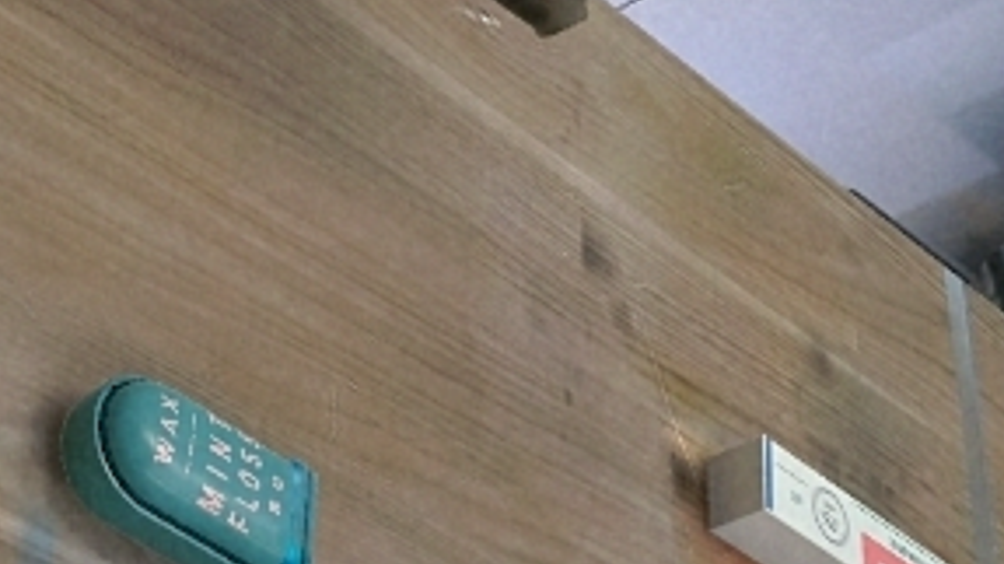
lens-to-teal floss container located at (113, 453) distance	779 mm
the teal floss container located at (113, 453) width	45 mm
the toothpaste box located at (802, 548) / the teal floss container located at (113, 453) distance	387 mm
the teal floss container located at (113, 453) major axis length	82 mm
